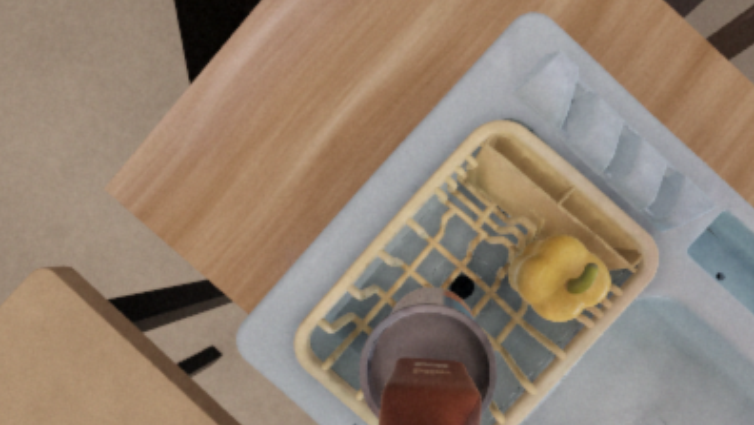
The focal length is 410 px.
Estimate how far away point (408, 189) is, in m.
0.235
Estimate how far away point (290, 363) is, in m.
0.239
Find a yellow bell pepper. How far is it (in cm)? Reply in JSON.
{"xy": [545, 283], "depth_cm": 21.5}
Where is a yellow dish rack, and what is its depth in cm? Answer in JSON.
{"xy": [528, 168], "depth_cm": 25.3}
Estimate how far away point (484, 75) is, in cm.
23.4
